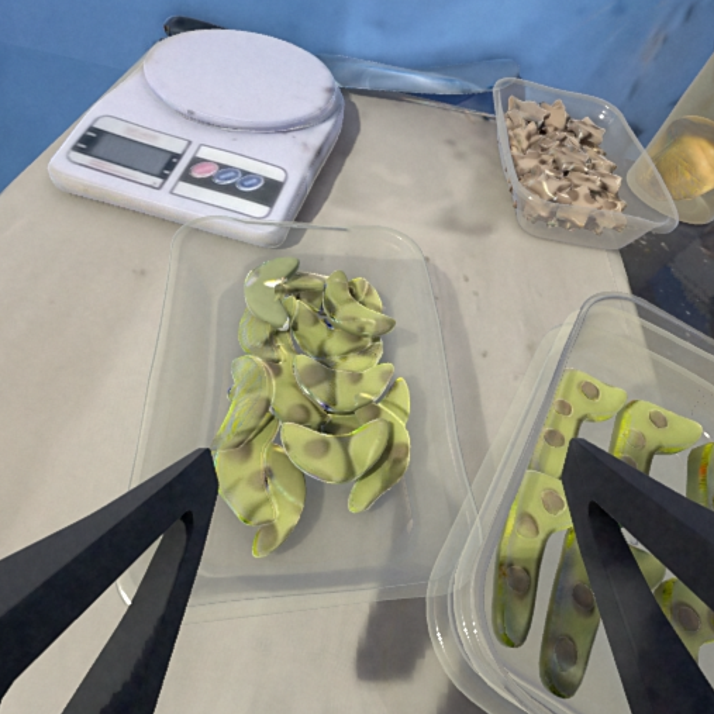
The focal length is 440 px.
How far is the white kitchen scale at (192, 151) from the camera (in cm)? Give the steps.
Real span ≈ 16.0 cm
Edges: (104, 96), (326, 157)
Apparent span = √((326 - 104)² + (157 - 96)²) = 230 px
Distance from the camera = focal length × real span / apparent span = 440 × 16.0 / 230 = 30.6 cm
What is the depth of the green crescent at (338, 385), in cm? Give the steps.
Real span ≈ 4.2 cm
Edges: (297, 381), (384, 390)
Apparent span = √((384 - 297)² + (390 - 381)²) = 87 px
Distance from the camera = focal length × real span / apparent span = 440 × 4.2 / 87 = 21.2 cm
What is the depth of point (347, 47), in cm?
42.7
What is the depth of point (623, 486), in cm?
8.4
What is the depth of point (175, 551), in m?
0.096
